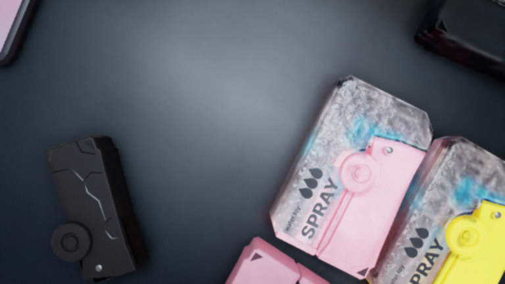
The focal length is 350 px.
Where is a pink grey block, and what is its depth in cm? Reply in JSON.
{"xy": [359, 210], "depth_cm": 17.5}
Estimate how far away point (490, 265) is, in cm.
17.5
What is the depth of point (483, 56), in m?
0.177
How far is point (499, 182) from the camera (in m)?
0.176
